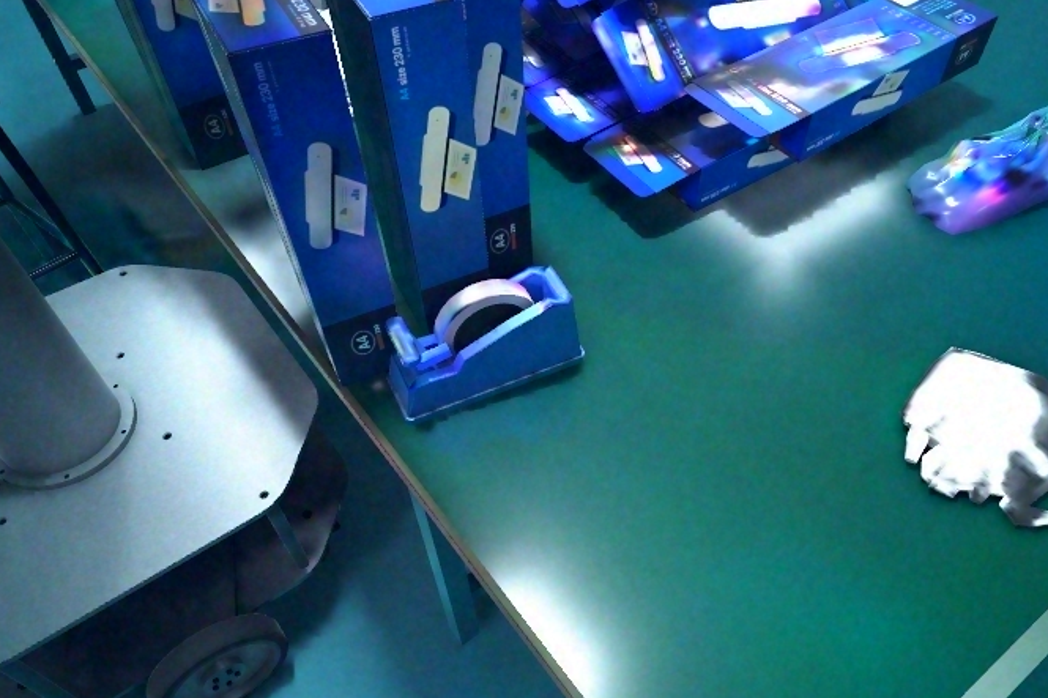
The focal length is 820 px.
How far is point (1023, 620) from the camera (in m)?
0.690
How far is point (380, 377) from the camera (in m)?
0.835
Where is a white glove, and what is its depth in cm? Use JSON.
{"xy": [976, 394], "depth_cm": 81.3}
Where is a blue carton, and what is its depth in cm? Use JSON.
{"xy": [293, 92], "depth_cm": 58.6}
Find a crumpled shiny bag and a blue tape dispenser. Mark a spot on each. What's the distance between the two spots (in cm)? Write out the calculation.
Crumpled shiny bag: at (963, 200), depth: about 98.4 cm
Blue tape dispenser: at (531, 342), depth: about 79.7 cm
Offset across the image: about 53.8 cm
Depth offset = 98.4 - 79.7 = 18.7 cm
Distance = sqrt(offset across the image^2 + depth offset^2) = sqrt(53.8^2 + 18.7^2) = 57.0 cm
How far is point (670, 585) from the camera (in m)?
0.702
